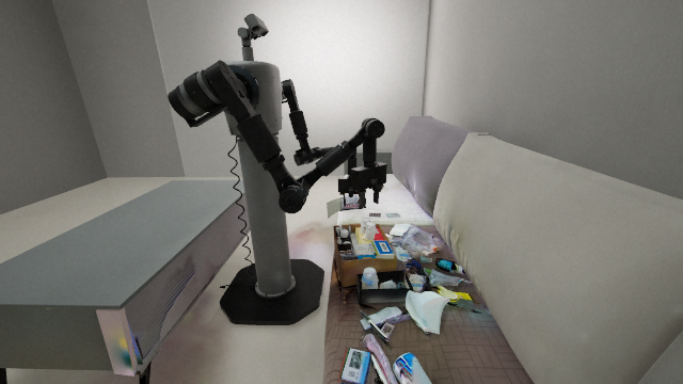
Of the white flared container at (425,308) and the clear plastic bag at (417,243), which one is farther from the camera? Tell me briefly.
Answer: the clear plastic bag
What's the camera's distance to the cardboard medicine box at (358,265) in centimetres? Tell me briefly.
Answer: About 95.8 centimetres from the camera.
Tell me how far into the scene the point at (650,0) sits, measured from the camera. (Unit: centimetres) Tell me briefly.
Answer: The point at (650,0) sits about 75.7 centimetres away.
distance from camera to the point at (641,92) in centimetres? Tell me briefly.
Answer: Looks like 78.2 centimetres.
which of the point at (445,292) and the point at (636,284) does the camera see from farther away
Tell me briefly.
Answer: The point at (445,292), it's more distant.
